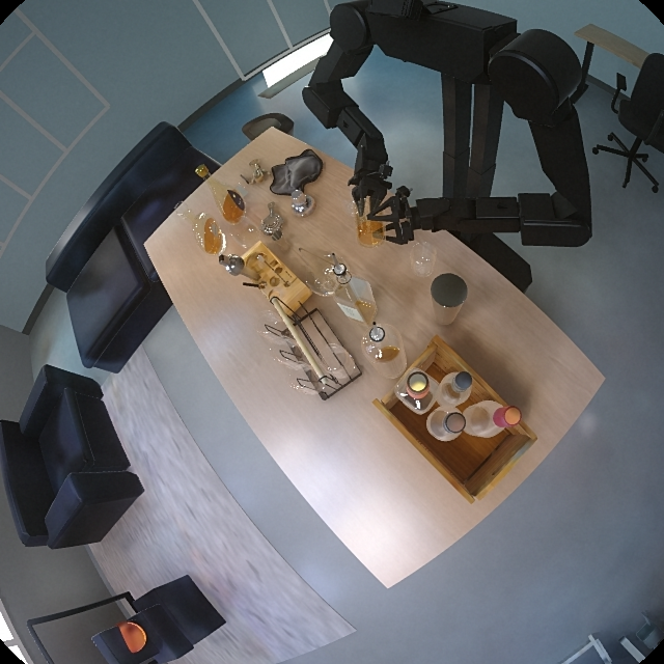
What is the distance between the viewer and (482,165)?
667mm

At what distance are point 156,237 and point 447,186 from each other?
1.24 m

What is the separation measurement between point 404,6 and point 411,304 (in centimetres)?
69.0

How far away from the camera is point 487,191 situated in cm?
79.0

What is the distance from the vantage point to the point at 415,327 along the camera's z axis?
799mm

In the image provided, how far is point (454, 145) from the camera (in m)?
0.69

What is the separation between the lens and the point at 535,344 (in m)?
0.69

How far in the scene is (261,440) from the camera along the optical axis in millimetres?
823

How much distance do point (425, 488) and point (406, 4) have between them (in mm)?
950

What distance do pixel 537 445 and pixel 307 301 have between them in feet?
2.46

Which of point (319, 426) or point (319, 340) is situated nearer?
point (319, 426)

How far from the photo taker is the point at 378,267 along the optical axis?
879mm

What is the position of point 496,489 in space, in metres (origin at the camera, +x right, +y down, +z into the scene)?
(0.401, 0.383, 0.621)

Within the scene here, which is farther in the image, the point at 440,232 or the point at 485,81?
the point at 440,232

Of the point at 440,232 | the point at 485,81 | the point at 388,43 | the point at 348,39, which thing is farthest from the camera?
the point at 440,232

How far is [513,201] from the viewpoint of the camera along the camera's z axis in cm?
58.1

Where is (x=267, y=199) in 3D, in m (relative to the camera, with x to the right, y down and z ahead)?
(-0.245, -0.500, 1.090)
